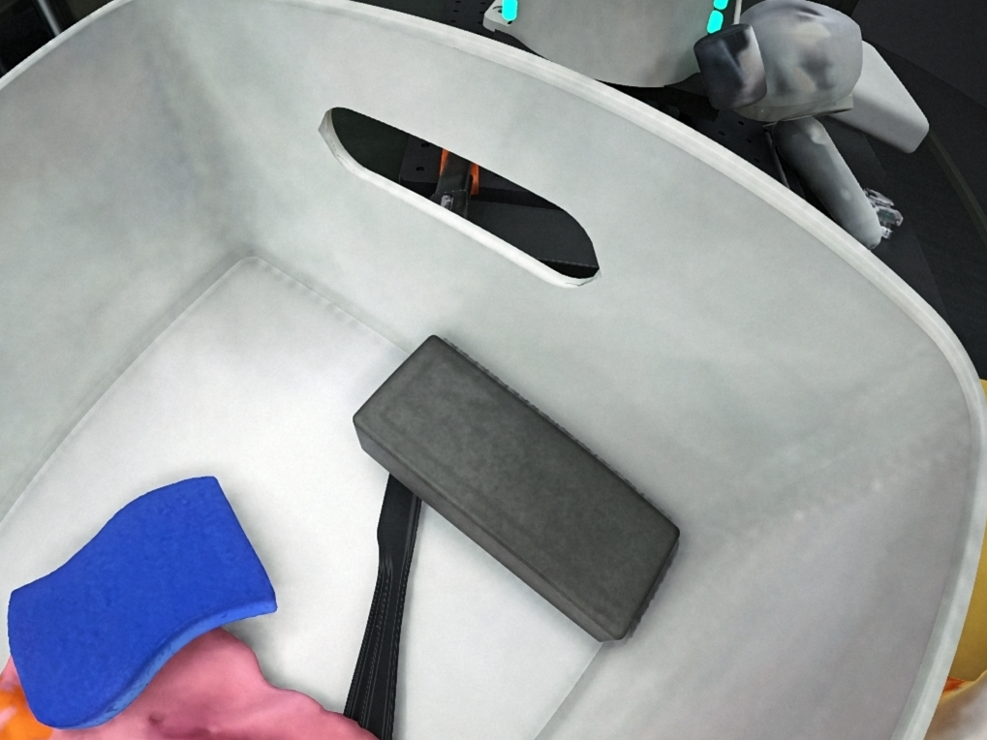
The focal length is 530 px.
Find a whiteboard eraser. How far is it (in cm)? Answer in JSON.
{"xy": [590, 560], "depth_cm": 18.5}
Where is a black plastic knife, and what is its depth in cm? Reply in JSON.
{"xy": [372, 705], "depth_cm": 18.6}
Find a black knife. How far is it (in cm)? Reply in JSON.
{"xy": [368, 644], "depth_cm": 19.7}
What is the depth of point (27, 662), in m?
0.15
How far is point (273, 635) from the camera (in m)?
0.20
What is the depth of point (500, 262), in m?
0.16
